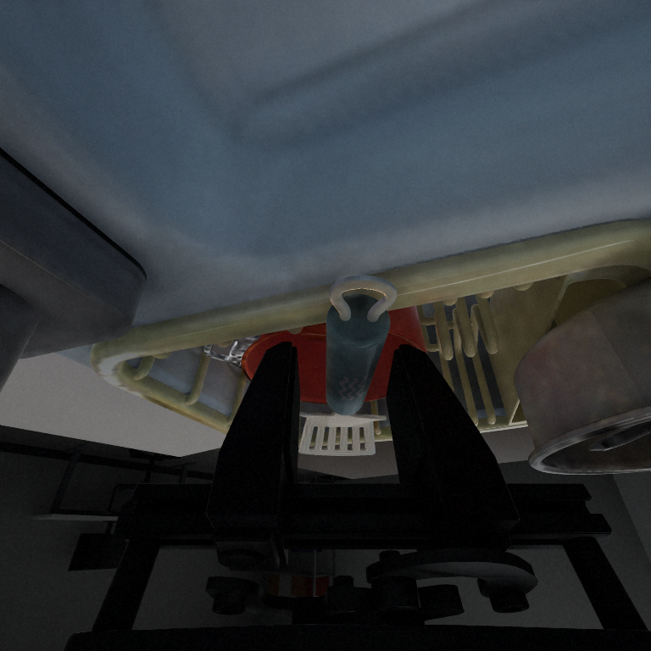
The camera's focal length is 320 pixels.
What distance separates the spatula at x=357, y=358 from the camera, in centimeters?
It's 7.5 cm away.
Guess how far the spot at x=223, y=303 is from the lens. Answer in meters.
About 0.091 m from the camera.
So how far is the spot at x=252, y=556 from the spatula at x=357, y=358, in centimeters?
Around 4.5 cm.
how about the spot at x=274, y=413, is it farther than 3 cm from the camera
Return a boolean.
true
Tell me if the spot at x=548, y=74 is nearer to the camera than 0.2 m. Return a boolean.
true
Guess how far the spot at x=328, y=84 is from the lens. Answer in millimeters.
About 100 mm.
